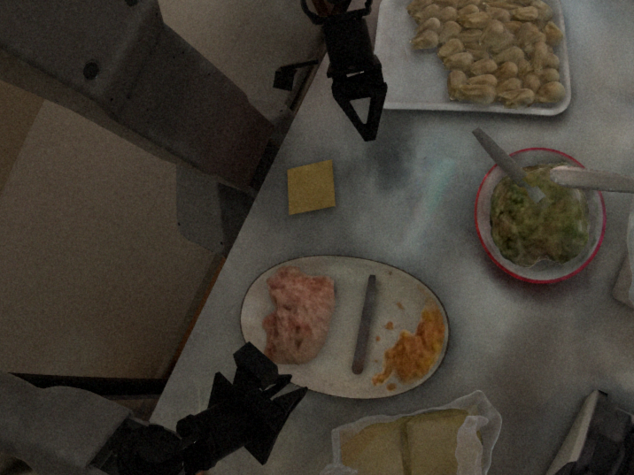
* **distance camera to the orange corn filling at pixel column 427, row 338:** 23.1 inches
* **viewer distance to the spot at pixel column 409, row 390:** 22.6 inches
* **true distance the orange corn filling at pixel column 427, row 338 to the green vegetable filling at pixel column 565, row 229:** 8.8 inches
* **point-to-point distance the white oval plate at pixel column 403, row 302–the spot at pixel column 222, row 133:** 19.0 inches
